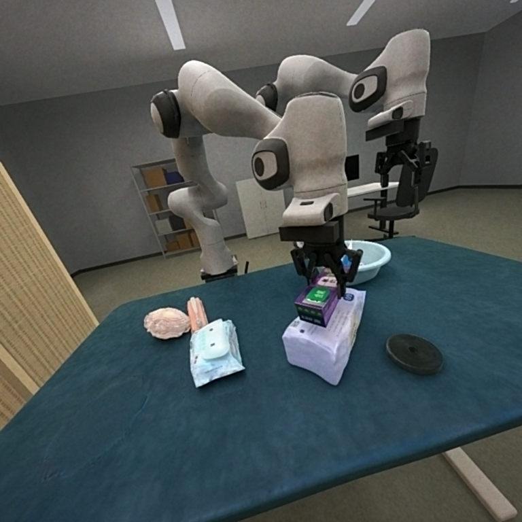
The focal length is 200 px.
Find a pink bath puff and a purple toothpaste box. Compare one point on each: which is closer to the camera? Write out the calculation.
Pink bath puff: pixel (156, 319), depth ≈ 53.9 cm
Purple toothpaste box: pixel (315, 295), depth ≈ 37.0 cm
Comparison: 37.0 < 53.9
Answer: purple toothpaste box
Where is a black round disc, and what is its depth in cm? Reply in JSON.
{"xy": [430, 359], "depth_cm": 36.2}
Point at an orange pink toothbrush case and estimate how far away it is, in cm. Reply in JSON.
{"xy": [192, 312], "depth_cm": 64.6}
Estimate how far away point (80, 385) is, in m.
0.479
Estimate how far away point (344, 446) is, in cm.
28.5
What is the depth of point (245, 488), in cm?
26.5
